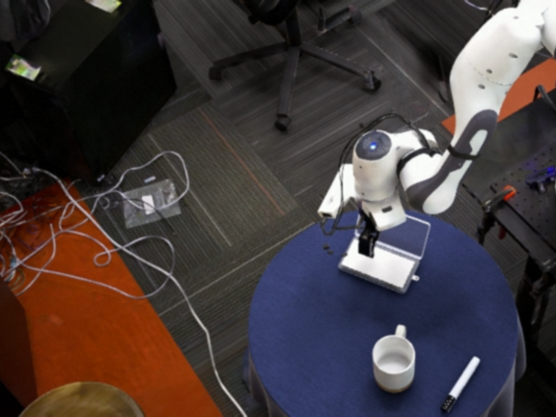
As the crow flies, the plastic case @ (416, 229) to the white marker @ (462, 379) is thirty-six centimetres.
From the viewpoint of this photo, the white mug @ (396, 378) is one hundred eighty-seven centimetres away.
The office chair @ (295, 45) is at a depth of three hundred forty centimetres.
In camera coordinates, the surface at (27, 323) has a depth of three hundred centimetres.
